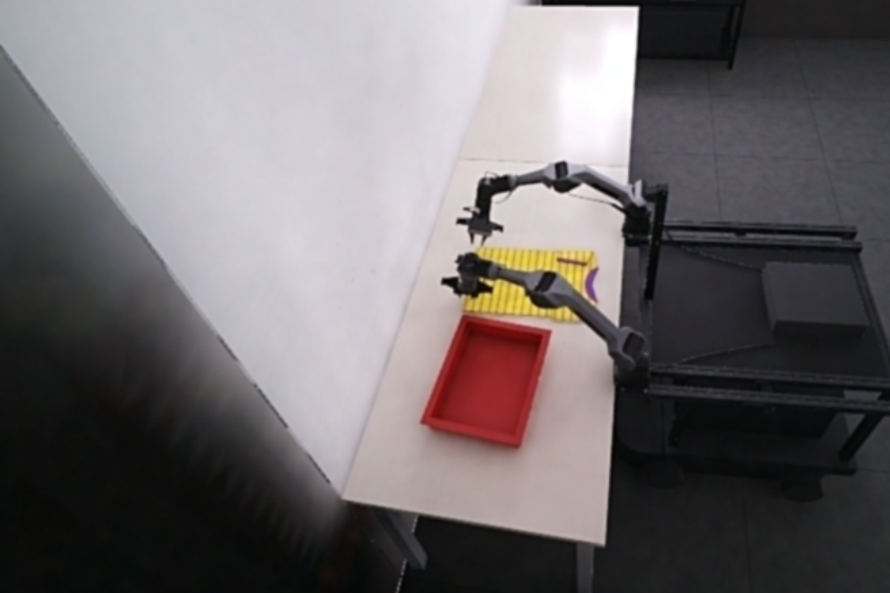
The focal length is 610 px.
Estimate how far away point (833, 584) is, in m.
2.064
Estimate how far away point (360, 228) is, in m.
1.634
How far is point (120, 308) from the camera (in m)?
0.859
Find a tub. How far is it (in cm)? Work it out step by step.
Pixel: (471, 396)
Edge pixels: (442, 366), (535, 391)
Size in pixels = sqrt((535 - 442)**2 + (391 - 366)**2) = 96 px
Real size ~ 28.8 cm
Depth = focal length * real size / size in pixels = 610 * 28.8 / 96 = 183.0 cm
